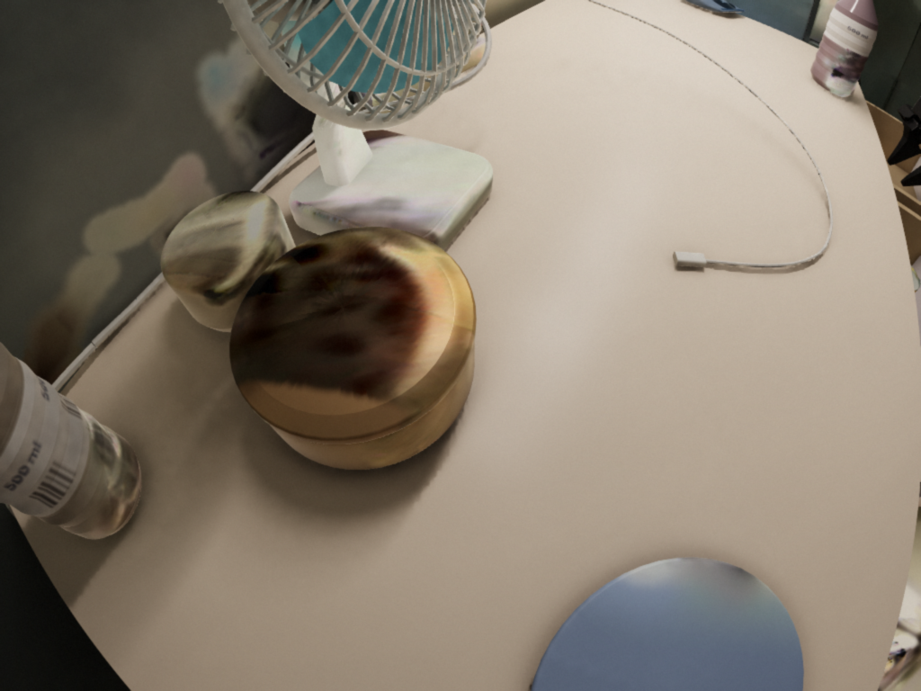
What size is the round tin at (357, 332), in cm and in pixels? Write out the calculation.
Actual size ≈ 12.0 cm
Edge pixels: (240, 392), (466, 278)
Size in pixels = √((466 − 240)² + (392 − 278)²) = 253 px
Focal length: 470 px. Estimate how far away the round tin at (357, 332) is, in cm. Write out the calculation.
Distance = focal length × actual size / size in pixels = 470 × 12.0 / 253 = 22.3 cm
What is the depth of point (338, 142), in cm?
28.7
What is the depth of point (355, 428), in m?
0.188
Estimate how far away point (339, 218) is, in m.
0.293
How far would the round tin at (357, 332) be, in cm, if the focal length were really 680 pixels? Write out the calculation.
Distance = focal length × actual size / size in pixels = 680 × 12.0 / 253 = 32.3 cm
